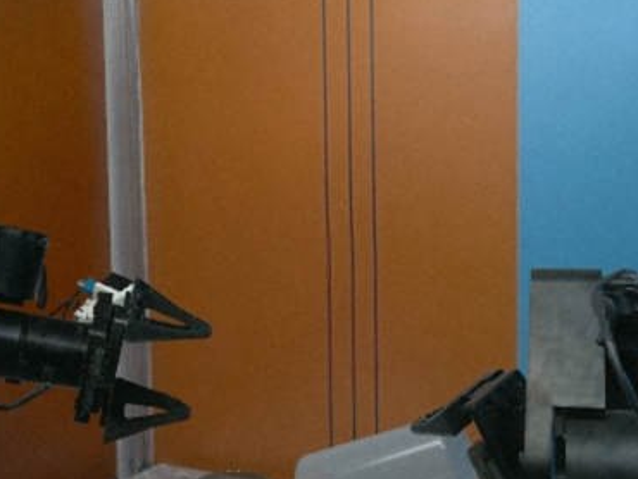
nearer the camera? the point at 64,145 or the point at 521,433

the point at 521,433

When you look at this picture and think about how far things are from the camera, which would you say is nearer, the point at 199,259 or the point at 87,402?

the point at 87,402

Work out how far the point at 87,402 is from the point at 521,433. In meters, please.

0.38 m

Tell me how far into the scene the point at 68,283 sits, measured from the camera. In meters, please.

1.42 m

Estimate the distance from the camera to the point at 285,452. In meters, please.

1.46 m

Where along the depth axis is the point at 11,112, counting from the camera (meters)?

1.30 m

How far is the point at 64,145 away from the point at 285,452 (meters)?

0.55 m

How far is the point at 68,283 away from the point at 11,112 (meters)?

0.27 m

